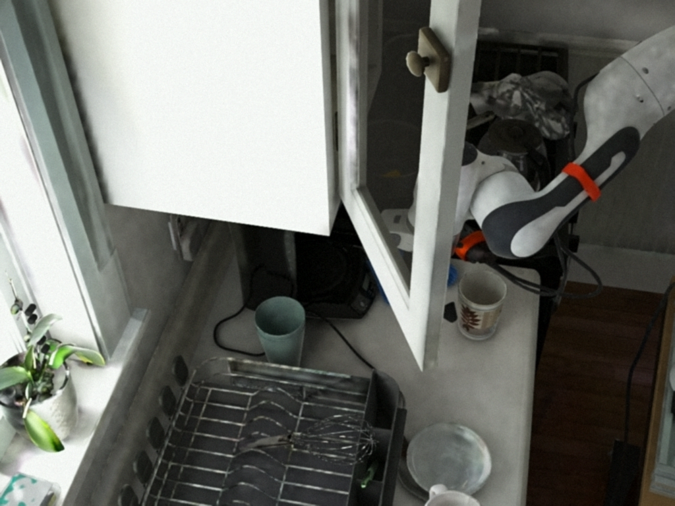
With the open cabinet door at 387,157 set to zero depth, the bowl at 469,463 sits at 51 centimeters.
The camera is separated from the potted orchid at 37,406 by 107 centimeters.
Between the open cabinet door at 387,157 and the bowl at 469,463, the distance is 70 centimeters.
